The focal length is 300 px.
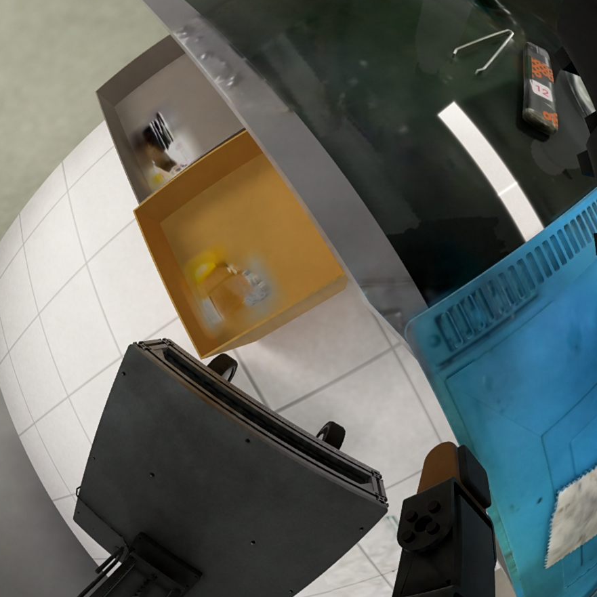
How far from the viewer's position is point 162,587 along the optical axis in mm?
390

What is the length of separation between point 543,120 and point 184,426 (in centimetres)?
56.9

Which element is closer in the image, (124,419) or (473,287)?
(473,287)

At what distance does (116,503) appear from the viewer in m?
0.470

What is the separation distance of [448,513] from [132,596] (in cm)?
68.5

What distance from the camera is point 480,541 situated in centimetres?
5.9

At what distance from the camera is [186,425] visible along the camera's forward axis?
1.488 ft

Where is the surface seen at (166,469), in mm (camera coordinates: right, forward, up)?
(-242, 456, -312)

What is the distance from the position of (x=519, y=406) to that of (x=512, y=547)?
3.83 inches

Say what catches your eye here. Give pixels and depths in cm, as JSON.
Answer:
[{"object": "metal tweezers", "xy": [482, 39], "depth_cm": 11.4}, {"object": "greyish-white cleaning cloth", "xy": [579, 491], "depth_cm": 9.5}]

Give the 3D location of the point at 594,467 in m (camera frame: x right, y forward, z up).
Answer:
(0.174, 0.095, -0.097)

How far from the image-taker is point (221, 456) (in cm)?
44.3

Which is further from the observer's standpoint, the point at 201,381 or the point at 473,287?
the point at 201,381

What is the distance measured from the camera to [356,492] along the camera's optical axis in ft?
1.368

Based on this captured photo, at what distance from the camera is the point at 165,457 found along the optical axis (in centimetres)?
45.7

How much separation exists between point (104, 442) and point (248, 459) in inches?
12.55

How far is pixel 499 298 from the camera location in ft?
0.371
